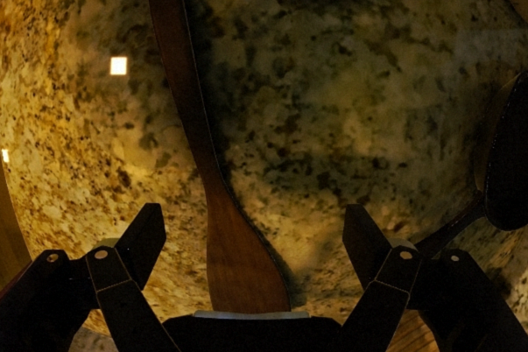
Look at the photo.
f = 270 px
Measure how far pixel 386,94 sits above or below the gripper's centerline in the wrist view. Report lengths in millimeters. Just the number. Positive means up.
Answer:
+57
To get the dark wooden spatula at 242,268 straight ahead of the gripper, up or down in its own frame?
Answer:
down
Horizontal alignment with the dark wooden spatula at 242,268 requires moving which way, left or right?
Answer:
left
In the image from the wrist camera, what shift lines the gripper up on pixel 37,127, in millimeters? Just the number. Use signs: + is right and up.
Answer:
(-202, +35)
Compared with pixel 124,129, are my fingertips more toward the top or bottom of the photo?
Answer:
bottom
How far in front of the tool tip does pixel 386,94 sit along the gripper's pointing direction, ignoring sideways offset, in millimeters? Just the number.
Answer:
57
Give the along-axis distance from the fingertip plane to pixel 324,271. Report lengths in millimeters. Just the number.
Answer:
65
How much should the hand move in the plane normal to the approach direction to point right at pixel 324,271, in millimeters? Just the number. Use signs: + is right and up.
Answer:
(+64, -103)
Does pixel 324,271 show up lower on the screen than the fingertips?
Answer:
yes
